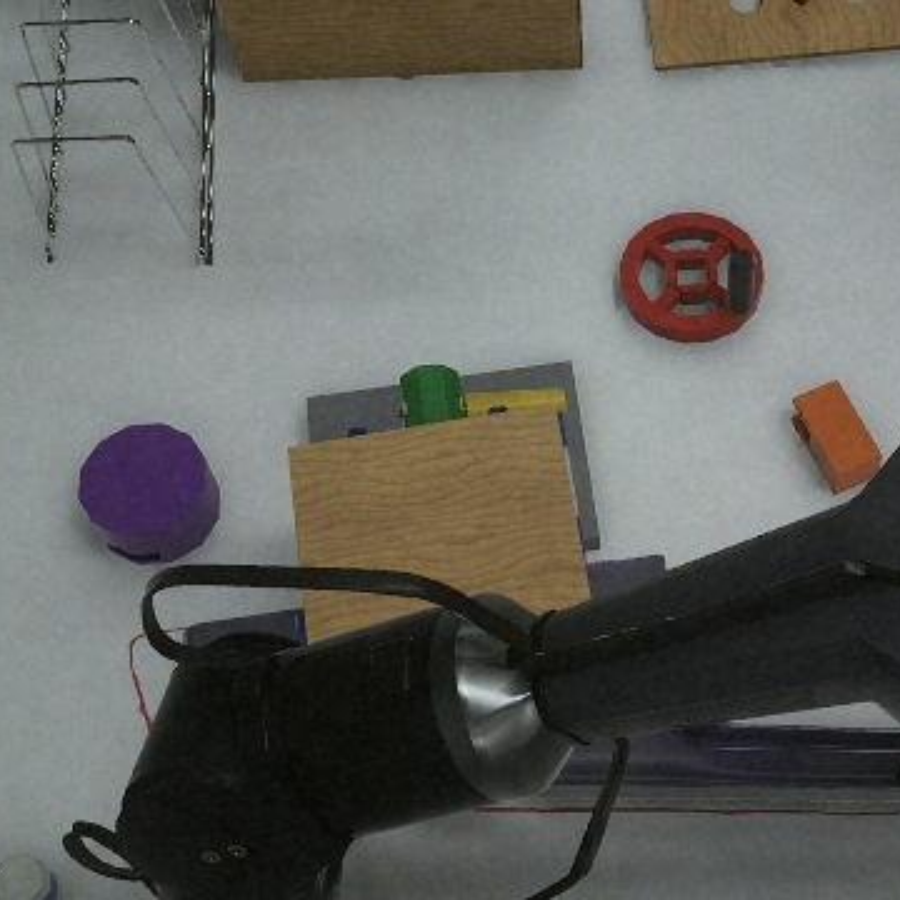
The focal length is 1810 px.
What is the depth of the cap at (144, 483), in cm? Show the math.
Actual size ≈ 6.5 cm
Edge pixels: (114, 435), (187, 552)
Apparent size = sqrt((187 - 114)^2 + (552 - 435)^2) = 138 px
Depth = focal length * actual size / apparent size = 1810 * 6.5 / 138 = 85.3 cm
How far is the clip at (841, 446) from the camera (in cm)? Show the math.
Actual size ≈ 5.1 cm
Edge pixels: (808, 390), (862, 482)
Apparent size = sqrt((862 - 808)^2 + (482 - 390)^2) = 107 px
Depth = focal length * actual size / apparent size = 1810 * 5.1 / 107 = 86.3 cm
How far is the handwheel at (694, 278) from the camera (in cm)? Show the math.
Actual size ≈ 7.3 cm
Edge pixels: (620, 278), (764, 278)
Apparent size = 764 - 620 = 144 px
Depth = focal length * actual size / apparent size = 1810 * 7.3 / 144 = 91.8 cm
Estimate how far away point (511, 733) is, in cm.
47.2
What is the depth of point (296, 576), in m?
0.440
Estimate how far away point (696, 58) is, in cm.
98.9
